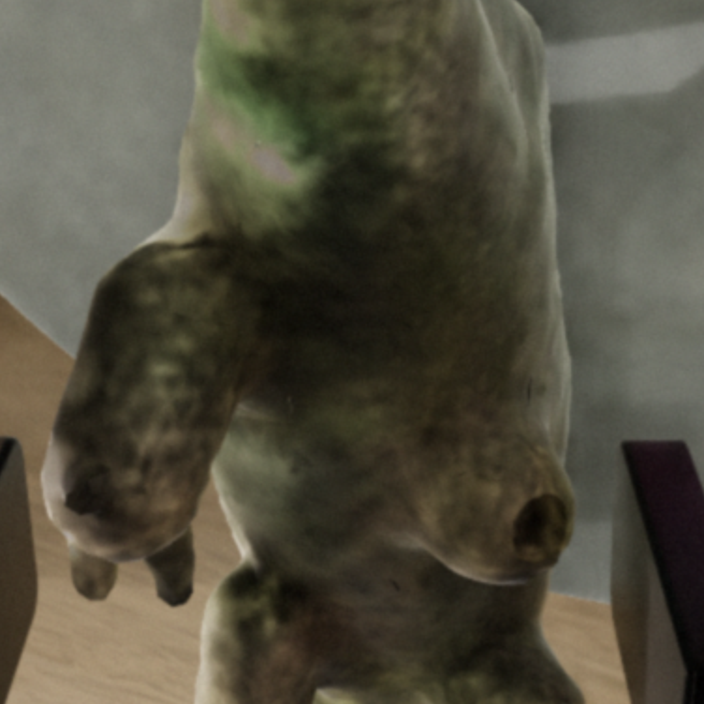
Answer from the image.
> What's the camera depth reading for the surface at (143, 654)?
a: 10.1 cm
b: 30.1 cm
c: 17.5 cm
b
> Would you say the surface at (6, 684) sits under 20 cm away from the camera?
a: No
b: Yes
b
> does the surface at (616, 673) sit closer to the lens than the surface at (304, 115) does
a: No
b: Yes
a
